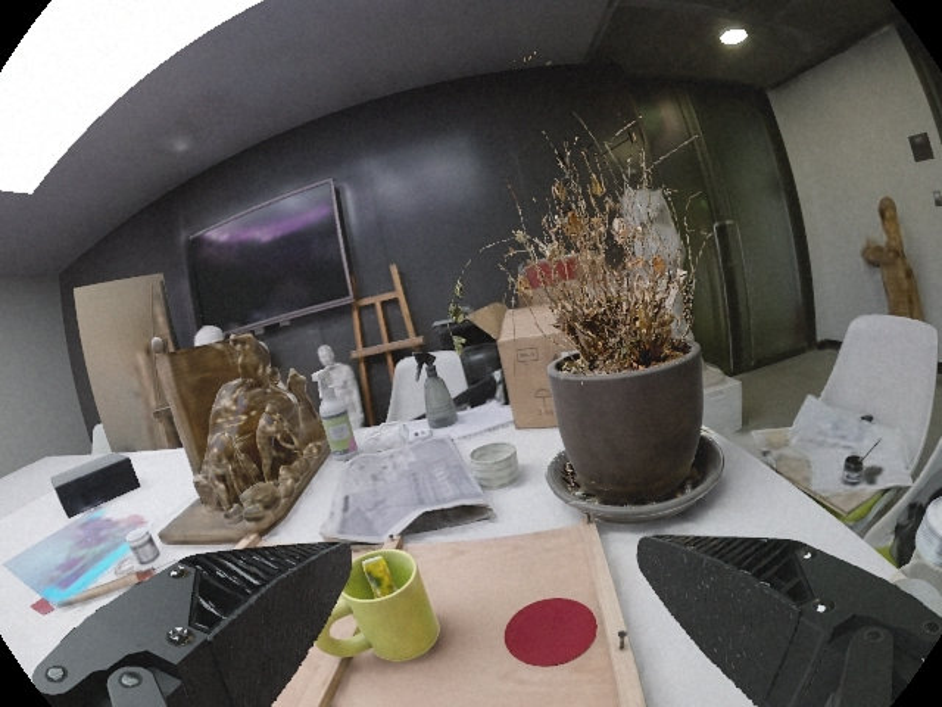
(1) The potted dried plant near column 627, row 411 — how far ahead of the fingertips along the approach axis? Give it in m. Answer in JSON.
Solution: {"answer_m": 0.294}
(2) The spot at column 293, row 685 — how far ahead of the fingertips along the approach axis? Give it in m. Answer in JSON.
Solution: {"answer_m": 0.143}
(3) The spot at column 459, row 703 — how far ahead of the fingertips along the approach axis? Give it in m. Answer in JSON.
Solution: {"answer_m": 0.122}
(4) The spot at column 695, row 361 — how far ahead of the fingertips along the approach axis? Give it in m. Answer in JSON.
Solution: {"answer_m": 0.291}
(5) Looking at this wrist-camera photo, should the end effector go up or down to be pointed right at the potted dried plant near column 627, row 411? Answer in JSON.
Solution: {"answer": "up"}
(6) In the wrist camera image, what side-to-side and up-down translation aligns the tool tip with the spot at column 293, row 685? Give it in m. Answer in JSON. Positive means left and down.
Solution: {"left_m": 0.184, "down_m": 0.251}
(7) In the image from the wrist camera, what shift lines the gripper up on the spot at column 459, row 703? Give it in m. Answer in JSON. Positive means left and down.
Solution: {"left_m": 0.018, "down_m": 0.221}
